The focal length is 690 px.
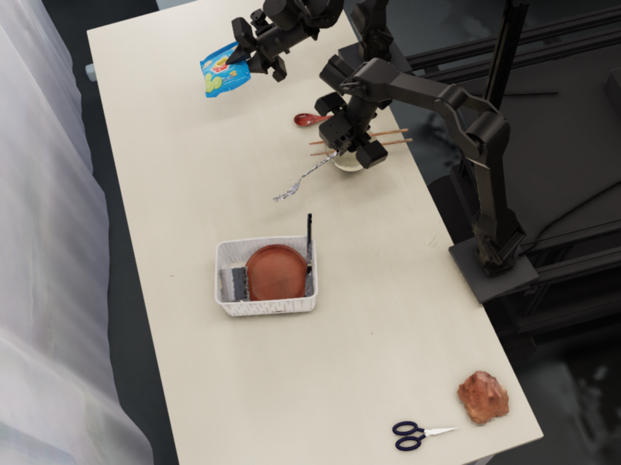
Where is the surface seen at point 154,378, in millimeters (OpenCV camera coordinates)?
(-503, 471, 2224)

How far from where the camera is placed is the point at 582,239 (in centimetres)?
155.1

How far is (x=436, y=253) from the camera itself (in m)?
1.544

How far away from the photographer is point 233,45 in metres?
1.623

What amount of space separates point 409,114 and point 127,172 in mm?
1302

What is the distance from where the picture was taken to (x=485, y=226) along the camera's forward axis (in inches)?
52.75

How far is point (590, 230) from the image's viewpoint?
1544 mm

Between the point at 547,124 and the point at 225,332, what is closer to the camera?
the point at 225,332

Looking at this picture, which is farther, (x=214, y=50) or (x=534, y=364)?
(x=534, y=364)

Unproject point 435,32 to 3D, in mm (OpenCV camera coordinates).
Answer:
(514, -824, 2837)

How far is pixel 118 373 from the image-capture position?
2238mm

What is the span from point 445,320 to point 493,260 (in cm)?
17.8

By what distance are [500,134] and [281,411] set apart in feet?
2.277

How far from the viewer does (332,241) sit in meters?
1.573

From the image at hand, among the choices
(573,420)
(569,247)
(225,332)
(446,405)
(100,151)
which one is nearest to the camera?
(446,405)

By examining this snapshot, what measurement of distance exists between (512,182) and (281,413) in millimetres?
765

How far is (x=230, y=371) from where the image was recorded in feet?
4.742
